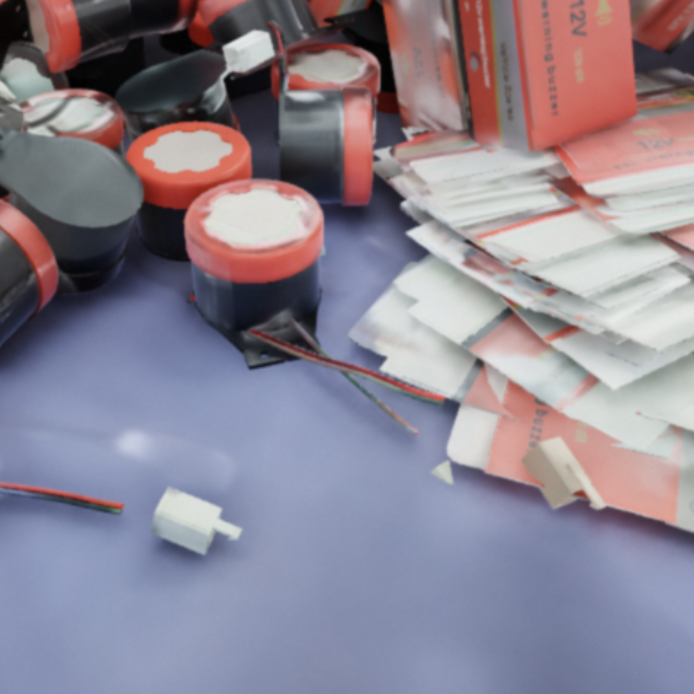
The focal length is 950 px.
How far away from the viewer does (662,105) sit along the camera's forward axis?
1.376ft

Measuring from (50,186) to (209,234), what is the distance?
66 millimetres

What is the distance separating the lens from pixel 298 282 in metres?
0.348

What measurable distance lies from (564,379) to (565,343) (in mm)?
12

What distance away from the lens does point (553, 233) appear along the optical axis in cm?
34.7

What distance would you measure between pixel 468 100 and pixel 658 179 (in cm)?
9.2

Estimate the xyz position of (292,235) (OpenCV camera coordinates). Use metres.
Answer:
(-0.020, -0.041, 0.339)

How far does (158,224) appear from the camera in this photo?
38.1cm

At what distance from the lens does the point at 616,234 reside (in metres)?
0.343

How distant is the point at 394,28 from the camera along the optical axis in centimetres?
44.4

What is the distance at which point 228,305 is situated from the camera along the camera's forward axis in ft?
1.142

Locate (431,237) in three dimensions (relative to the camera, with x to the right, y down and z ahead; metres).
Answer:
(0.032, -0.043, 0.372)

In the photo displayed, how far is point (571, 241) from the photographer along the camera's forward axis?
13.42 inches

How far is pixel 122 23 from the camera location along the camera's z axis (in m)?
0.425

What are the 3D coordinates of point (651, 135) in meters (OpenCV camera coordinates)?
(0.121, -0.086, 0.390)
